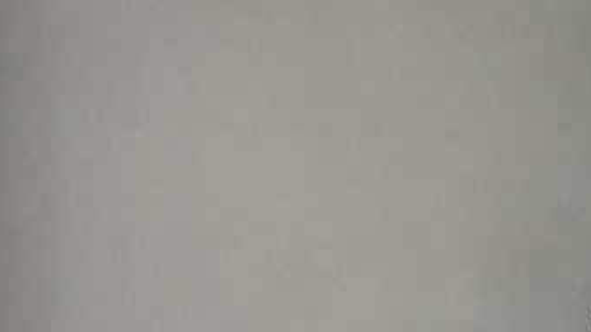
- Tell me the distance from the viewpoint to the spot at pixel (34, 290). Report lengths in centimeters.
- Looking through the camera, the spot at pixel (34, 290) is about 29.4 cm away.
- Give me the range from the camera to the spot at pixel (87, 13). Report lengths in centimeters.
- The distance between the camera and the spot at pixel (87, 13) comes out to 27.7 cm.
- What's the distance between the spot at pixel (389, 39) and the spot at pixel (335, 295)? Report lengths in centimeters.
- The spot at pixel (335, 295) lies at a distance from the spot at pixel (389, 39) of about 6.6 cm.
- In this picture, how far from the camera is the spot at pixel (152, 44)? Report lengths in centimeters.
- The depth of the spot at pixel (152, 44) is 28.6 cm.
- Checking: how far is the spot at pixel (335, 295) from my camera right now? Report lengths in centimeters.
- The depth of the spot at pixel (335, 295) is 32.9 cm.
- How far back from the lens is the spot at pixel (451, 153)? Report lengths in centimeters.
- The spot at pixel (451, 153) appears at a camera distance of 32.9 cm.
- If you stretched a string from the spot at pixel (259, 148) straight to the spot at pixel (87, 13), how long would it be? Report lengths in centimeters.
- Straight-line distance, the spot at pixel (259, 148) to the spot at pixel (87, 13): 5.3 cm.
